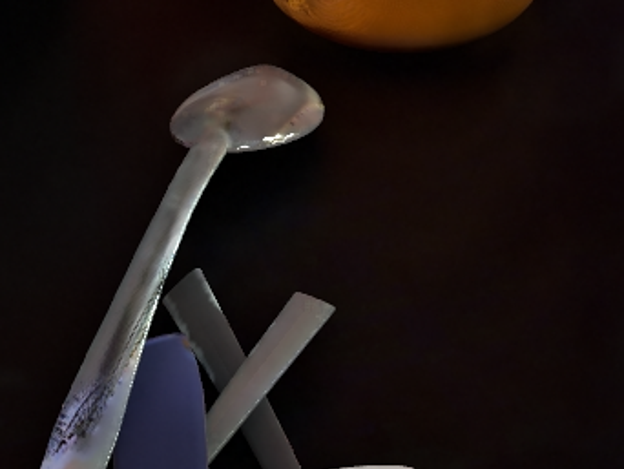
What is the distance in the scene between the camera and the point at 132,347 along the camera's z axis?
360 millimetres

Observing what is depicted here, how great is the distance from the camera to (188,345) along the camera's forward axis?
0.371 m

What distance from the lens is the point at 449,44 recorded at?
1.554 feet

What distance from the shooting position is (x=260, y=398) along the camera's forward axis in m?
0.356

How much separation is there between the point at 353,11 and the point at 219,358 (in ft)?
0.436

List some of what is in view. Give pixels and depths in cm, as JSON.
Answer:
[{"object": "dark blue utensil", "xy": [156, 402], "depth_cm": 35.3}, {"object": "metal spoon", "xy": [227, 108], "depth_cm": 42.0}]

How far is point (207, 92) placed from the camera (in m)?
0.437

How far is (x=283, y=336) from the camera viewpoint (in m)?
0.366

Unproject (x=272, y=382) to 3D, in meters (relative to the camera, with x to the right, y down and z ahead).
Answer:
(-0.008, 0.032, 0.358)

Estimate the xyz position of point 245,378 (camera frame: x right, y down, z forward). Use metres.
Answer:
(-0.014, 0.031, 0.360)

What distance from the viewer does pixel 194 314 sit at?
38.3cm

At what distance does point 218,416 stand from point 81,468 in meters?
0.031

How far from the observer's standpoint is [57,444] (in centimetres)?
34.5
